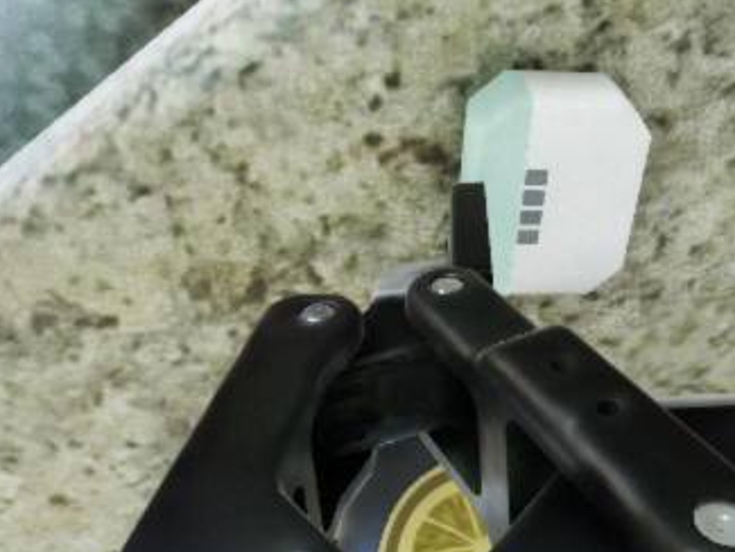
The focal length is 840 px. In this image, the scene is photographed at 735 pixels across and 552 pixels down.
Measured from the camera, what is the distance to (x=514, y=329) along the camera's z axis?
4.31 inches

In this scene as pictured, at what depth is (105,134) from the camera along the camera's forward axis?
0.732 ft

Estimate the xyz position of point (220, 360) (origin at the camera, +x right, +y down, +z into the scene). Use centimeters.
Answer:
(-4.3, 2.5, 26.8)

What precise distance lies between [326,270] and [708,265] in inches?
4.59

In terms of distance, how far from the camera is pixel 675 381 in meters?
0.279

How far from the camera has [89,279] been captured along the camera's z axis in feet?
0.814

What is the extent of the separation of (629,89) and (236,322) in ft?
0.434

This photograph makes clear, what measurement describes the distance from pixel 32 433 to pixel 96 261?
2.85 inches

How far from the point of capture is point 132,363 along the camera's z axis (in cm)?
26.8

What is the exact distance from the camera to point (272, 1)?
201 millimetres

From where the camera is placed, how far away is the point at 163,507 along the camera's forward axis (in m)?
0.090

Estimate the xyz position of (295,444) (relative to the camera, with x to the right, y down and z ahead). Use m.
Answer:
(-0.008, 0.019, 0.100)

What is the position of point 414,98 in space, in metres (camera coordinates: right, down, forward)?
(0.013, -0.046, 0.214)

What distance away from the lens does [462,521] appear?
254 mm

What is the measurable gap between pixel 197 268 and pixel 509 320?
15.0 centimetres

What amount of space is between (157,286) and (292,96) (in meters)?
0.072

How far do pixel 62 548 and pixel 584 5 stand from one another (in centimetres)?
25.5

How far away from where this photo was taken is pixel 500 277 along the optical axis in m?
0.223
